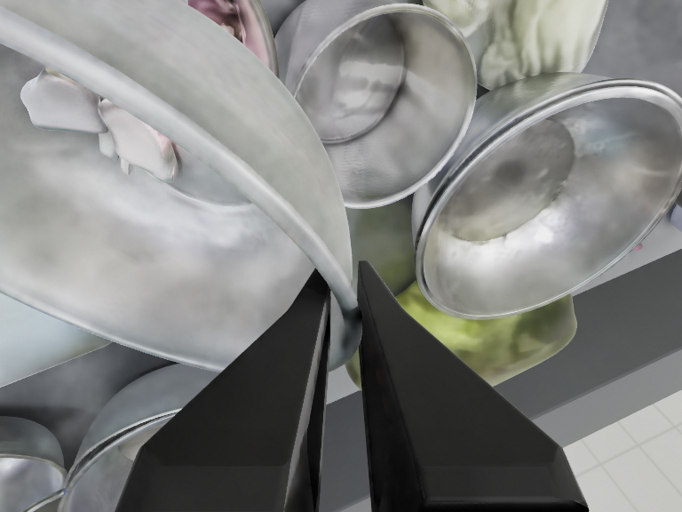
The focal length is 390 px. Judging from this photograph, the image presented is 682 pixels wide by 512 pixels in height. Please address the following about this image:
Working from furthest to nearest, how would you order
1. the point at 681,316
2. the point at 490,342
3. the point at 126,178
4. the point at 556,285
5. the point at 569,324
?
the point at 681,316
the point at 569,324
the point at 490,342
the point at 556,285
the point at 126,178

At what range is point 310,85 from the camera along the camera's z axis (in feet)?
0.946

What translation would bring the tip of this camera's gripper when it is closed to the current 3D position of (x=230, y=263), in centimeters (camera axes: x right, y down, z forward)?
(-5.3, -0.3, 6.2)

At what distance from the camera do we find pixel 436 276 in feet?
1.275

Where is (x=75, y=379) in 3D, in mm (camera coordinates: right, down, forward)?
(-282, 131, 410)

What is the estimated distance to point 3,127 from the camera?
0.136 meters

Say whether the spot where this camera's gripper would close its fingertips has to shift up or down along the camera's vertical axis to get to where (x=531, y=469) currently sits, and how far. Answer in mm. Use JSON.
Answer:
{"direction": "down", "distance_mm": 19}

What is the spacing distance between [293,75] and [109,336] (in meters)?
0.160

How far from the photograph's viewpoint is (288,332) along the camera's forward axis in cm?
7.4

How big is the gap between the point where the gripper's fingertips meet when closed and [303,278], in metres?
0.043

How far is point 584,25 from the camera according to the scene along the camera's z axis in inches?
11.93

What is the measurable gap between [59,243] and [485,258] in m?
0.388

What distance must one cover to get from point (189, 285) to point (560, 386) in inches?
57.44

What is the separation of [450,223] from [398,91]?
0.147 metres

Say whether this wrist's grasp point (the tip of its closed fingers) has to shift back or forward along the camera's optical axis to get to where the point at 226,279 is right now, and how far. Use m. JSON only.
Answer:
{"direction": "forward", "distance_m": 0.063}

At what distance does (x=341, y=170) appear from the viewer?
0.298 m

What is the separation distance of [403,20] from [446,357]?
26.7cm

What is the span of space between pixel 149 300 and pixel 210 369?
4.4cm

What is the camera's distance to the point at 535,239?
42.9cm

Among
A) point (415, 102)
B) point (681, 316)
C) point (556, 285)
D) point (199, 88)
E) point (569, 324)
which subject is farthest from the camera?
point (681, 316)

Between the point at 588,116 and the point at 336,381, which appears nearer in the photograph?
the point at 588,116

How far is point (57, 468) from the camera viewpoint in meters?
0.396

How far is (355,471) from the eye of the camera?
1.244 metres

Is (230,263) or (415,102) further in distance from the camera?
(415,102)

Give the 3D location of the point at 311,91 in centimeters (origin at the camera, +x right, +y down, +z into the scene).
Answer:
(-2.2, -12.4, 29.1)

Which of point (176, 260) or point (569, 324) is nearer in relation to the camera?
point (176, 260)

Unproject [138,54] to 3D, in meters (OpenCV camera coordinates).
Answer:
(-0.032, -0.032, 0.060)
